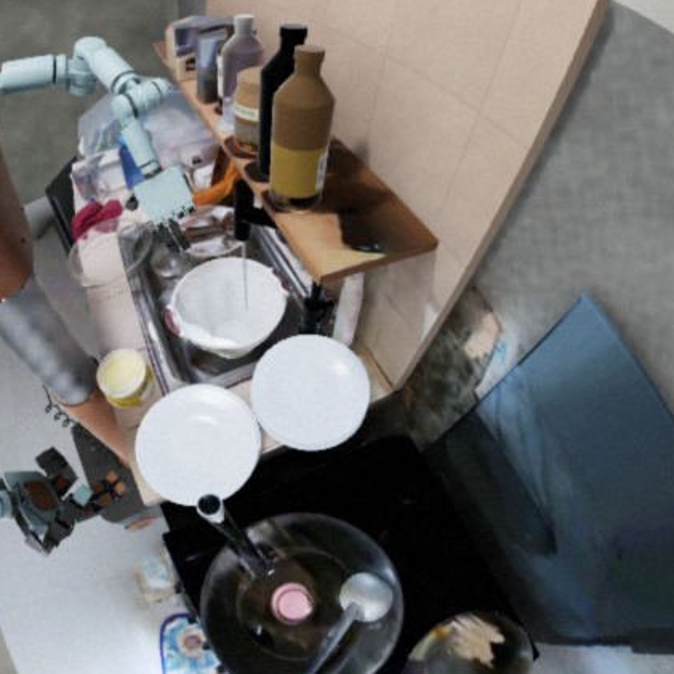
Camera-to-white basin @ (212, 298) range?
A) 1.59 m
B) 1.01 m
B
Depth of the brown sauce bottle @ (300, 183) from the viewer?
A) 0.05 m
B) 0.50 m
C) 0.11 m
D) 0.23 m
B
What depth does the camera see the stove glass lid @ (615, 521) at?
A) 0.38 m
B) 0.81 m
A
Is the round cooking pan @ (338, 671) nearer to the point the photo was taken from than the spot at (290, 109)?
A) Yes
B) No
B
What's the distance from my viewpoint to the spot at (288, 272)?
A) 1.00 m
B) 0.58 m
C) 0.20 m
D) 0.34 m
A
What's the camera's distance to the wooden shelf @ (353, 215)?
A) 0.55 m
B) 0.12 m
C) 0.06 m
D) 0.26 m
A
Which of these is closer to the viewer: the spot at (200, 98) or the spot at (461, 71)?
A) the spot at (461, 71)
B) the spot at (200, 98)
A
